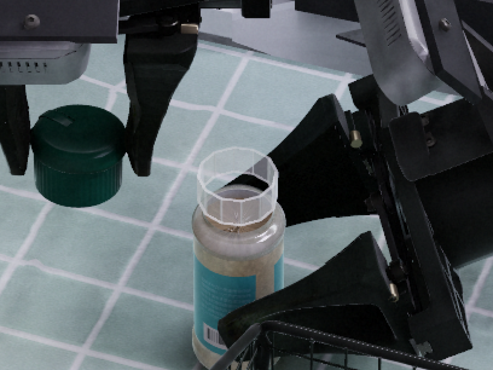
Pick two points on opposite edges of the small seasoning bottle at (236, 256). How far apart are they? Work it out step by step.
Physical size ≈ 3.6 cm
Edges: (193, 257), (283, 256)
Size in the image = √((283 − 193)² + (257 − 256)²) = 90 px
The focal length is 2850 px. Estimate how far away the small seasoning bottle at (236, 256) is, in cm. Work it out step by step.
Distance = focal length × physical size ÷ size in the image = 2850 × 3.6 ÷ 90 = 114.0 cm
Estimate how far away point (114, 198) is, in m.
1.233
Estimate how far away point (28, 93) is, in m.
1.281
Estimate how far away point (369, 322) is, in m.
1.114
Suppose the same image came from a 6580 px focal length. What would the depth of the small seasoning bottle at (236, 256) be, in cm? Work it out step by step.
Distance = focal length × physical size ÷ size in the image = 6580 × 3.6 ÷ 90 = 263.2 cm
